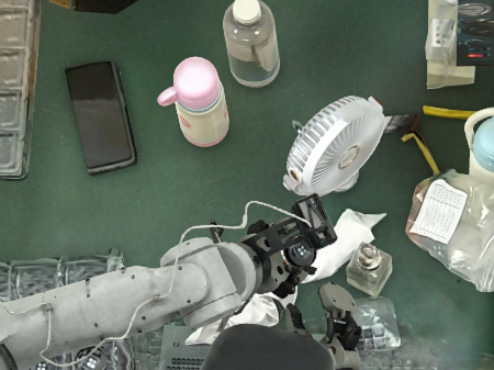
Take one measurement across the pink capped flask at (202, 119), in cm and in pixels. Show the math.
Physical span ≈ 7.5 cm
Endpoints: (181, 129), (227, 108)
Apparent span = √((227 − 181)² + (129 − 108)²) = 51 px
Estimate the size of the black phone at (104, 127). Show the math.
Physical span ≈ 16.6 cm
Endpoints: (90, 62), (114, 171)
Apparent span = √((114 − 90)² + (171 − 62)²) = 112 px
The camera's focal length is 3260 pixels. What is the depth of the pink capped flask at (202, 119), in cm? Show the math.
Distance from the camera = focal length × physical span ÷ apparent span = 3260 × 7.5 ÷ 51 = 479.4 cm
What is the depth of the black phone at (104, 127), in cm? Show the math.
Distance from the camera = focal length × physical span ÷ apparent span = 3260 × 16.6 ÷ 112 = 483.2 cm
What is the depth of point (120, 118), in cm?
462.0
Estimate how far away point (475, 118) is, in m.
4.409
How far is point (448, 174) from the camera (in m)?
4.554
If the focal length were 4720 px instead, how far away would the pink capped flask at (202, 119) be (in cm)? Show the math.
Distance from the camera = focal length × physical span ÷ apparent span = 4720 × 7.5 ÷ 51 = 694.1 cm
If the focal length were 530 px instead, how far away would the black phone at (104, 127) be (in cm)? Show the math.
Distance from the camera = focal length × physical span ÷ apparent span = 530 × 16.6 ÷ 112 = 78.6 cm
